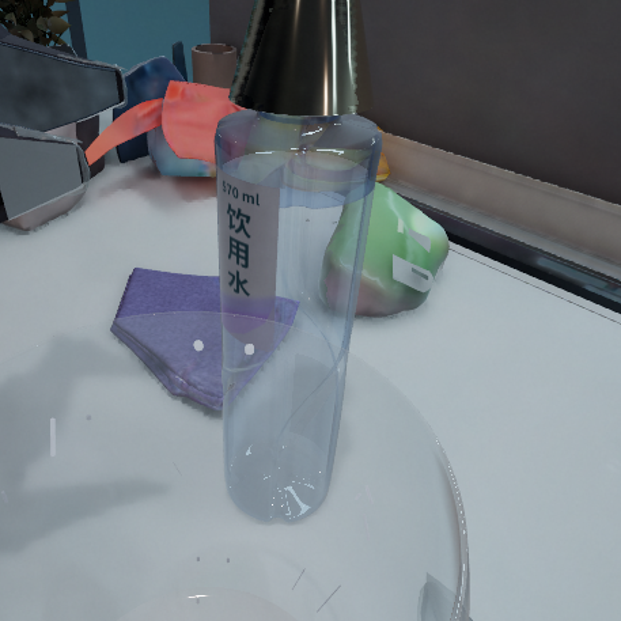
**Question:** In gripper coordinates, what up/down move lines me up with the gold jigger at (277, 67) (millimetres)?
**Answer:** up by 101 mm

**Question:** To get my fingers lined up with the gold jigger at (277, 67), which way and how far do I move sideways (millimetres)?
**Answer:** right by 14 mm

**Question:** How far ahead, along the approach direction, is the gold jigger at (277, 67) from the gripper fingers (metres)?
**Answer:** 0.116 m

